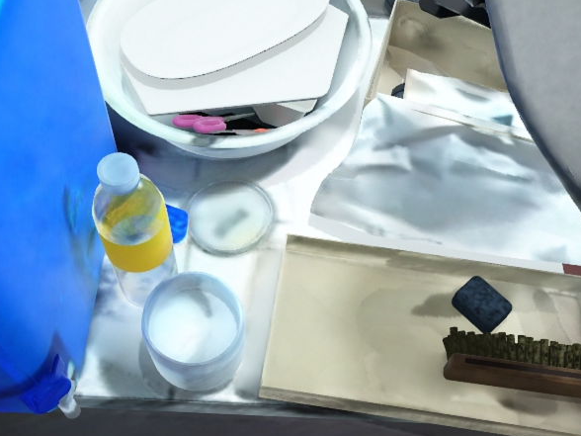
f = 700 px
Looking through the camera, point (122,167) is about 54.0 cm away.
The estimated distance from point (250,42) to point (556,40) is 51.8 cm.
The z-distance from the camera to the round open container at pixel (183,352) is 63.2 cm.
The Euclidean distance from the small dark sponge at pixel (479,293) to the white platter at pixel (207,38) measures 40.8 cm.
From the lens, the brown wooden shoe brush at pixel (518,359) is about 65.0 cm away.
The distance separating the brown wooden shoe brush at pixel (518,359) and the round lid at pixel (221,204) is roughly 34.1 cm.
